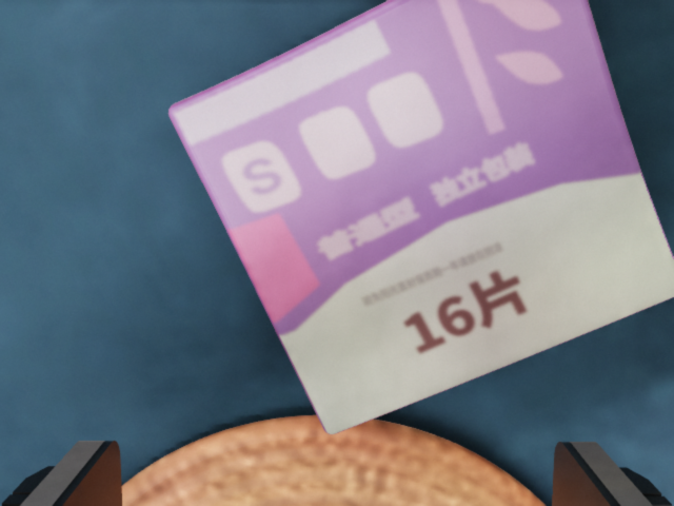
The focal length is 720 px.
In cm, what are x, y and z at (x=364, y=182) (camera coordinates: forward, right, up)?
(11.8, 0.5, 1.2)

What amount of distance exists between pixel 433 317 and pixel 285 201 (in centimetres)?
3.2

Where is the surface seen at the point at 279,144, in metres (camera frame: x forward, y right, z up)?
(0.117, -0.009, 0.018)

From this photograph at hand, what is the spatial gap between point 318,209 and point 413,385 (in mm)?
36

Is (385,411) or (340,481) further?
(340,481)

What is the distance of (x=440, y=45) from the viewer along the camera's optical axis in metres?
0.113

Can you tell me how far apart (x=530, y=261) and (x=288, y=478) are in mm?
88

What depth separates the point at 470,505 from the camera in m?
0.176

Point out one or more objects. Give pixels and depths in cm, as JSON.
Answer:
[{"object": "purple box", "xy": [450, 157], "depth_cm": 11.7}]

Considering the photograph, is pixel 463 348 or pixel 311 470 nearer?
pixel 463 348

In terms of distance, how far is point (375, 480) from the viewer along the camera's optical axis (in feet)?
0.575

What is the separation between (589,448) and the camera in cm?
13.4

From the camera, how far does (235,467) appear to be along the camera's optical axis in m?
0.175

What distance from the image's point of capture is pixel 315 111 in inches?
4.55

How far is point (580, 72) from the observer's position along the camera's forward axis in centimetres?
11.4

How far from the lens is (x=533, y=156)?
0.117 metres

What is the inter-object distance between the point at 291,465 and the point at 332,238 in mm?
77
